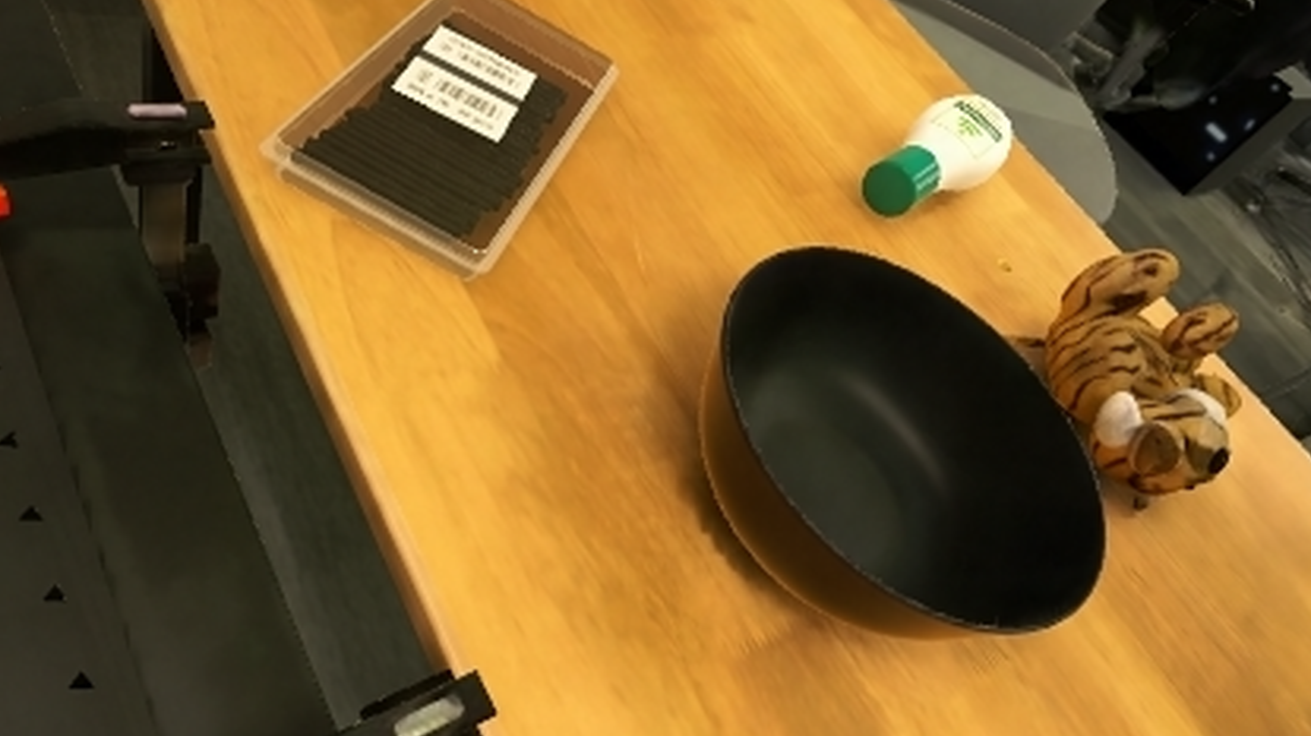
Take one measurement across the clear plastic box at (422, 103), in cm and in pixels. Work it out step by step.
Actual span: about 10.0 cm
Edge pixels: (354, 60), (545, 183)
Span in pixels = sqrt((545 - 354)^2 + (183 - 60)^2) = 227 px
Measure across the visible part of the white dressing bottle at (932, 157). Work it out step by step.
Actual span: about 5.5 cm
Edge pixels: (908, 132), (964, 189)
Span in pixels = sqrt((964 - 908)^2 + (189 - 132)^2) = 80 px
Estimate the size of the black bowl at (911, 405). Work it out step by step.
Actual span: about 16.7 cm
Edge pixels: (730, 300), (1055, 625)
Span in pixels = sqrt((1055 - 730)^2 + (625 - 300)^2) = 460 px
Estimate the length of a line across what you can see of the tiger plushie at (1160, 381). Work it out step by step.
Actual span: about 12.1 cm
Edge pixels: (1080, 274), (1224, 466)
Span in pixels = sqrt((1224 - 1080)^2 + (466 - 274)^2) = 240 px
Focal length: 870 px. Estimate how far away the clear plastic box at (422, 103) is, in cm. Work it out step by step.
Depth = focal length * actual span / span in pixels = 870 * 10.0 / 227 = 38.3 cm
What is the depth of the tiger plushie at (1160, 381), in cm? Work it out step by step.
Depth = focal length * actual span / span in pixels = 870 * 12.1 / 240 = 43.9 cm
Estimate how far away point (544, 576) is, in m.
0.302
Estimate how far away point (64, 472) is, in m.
0.250
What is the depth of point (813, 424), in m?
0.397
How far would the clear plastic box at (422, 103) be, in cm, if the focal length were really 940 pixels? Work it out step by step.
Depth = focal length * actual span / span in pixels = 940 * 10.0 / 227 = 41.4 cm
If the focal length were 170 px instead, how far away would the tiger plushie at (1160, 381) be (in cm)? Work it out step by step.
Depth = focal length * actual span / span in pixels = 170 * 12.1 / 240 = 8.6 cm
